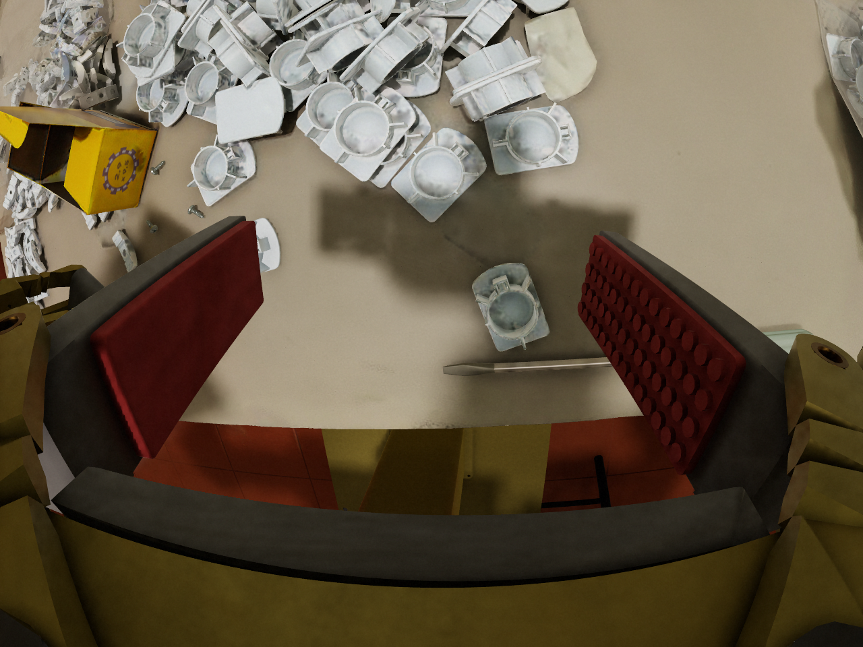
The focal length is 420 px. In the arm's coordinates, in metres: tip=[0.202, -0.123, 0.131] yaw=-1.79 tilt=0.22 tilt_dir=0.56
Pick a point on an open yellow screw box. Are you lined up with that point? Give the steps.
Open yellow screw box: pixel (67, 148)
Where the gripper would land: (454, 222)
Error right in the picture ≈ -0.255 m
Error up in the picture ≈ 0.056 m
Picture right, in the arm's axes = (cos(yaw), sin(yaw)) = (cos(-1.79), sin(-1.79)) = (-0.217, -0.976)
Picture up, in the arm's axes = (-sin(yaw), cos(yaw)) = (0.976, -0.217)
Move = error right · picture right + error up · picture up = -0.255 · (-0.217, -0.976) + 0.056 · (0.976, -0.217) = (0.110, 0.237) m
New position = tip + move = (0.202, -0.123) + (0.110, 0.237) = (0.312, 0.114) m
Length of the move = √(0.110² + 0.237²) = 0.261 m
Lined up (within 0.02 m)? 0.261 ≥ 0.02, so no
